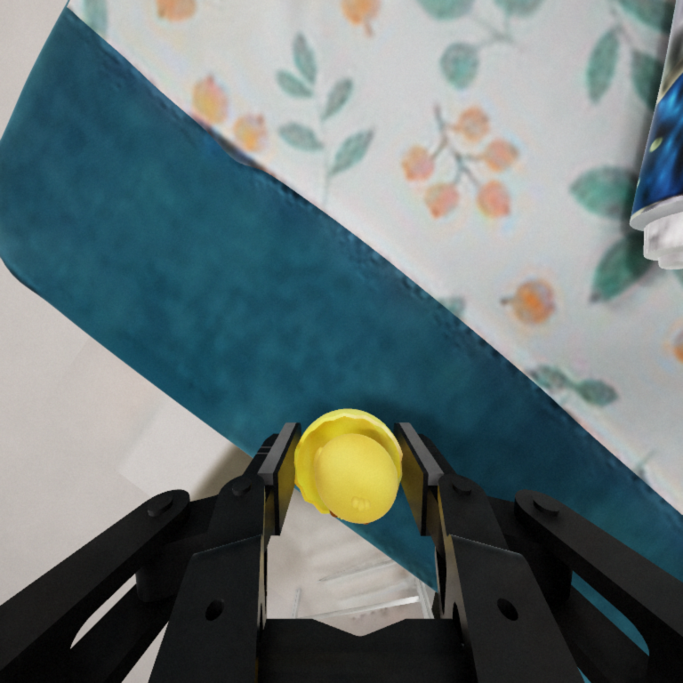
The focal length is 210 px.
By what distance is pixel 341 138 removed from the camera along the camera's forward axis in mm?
125

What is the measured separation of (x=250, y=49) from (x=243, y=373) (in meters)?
0.190

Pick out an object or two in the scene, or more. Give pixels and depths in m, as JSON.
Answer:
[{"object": "yellow rounded toy", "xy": [359, 478], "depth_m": 0.073}]

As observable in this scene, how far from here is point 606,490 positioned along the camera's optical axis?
0.142 metres

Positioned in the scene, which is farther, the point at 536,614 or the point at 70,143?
the point at 70,143

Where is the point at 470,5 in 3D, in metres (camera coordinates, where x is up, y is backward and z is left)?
(0.182, -0.117, -0.070)

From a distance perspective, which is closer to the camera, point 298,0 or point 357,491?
point 357,491

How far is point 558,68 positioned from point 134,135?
0.246m

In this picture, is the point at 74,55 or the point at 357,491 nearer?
the point at 357,491

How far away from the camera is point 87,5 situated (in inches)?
4.85

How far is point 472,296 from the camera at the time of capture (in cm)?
13.1

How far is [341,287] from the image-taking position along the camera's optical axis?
0.442ft

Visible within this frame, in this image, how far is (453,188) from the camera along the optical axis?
0.413 ft

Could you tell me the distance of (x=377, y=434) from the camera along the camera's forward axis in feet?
0.342

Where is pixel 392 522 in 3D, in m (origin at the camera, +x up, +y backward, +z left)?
(-0.126, -0.149, -0.036)

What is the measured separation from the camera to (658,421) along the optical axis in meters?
0.135

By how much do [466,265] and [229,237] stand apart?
147mm

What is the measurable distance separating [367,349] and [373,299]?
0.106ft
